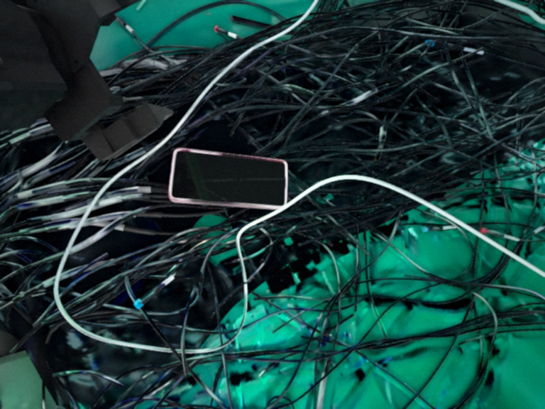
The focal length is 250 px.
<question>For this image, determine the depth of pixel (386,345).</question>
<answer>403mm.</answer>
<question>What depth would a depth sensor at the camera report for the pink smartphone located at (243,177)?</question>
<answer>360mm.</answer>
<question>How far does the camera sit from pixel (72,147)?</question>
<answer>345mm.</answer>
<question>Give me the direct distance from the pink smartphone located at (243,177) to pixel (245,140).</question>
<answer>74mm.</answer>
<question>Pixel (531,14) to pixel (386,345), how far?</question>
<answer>464mm.</answer>
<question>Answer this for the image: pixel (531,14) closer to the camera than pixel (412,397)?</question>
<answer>Yes.</answer>
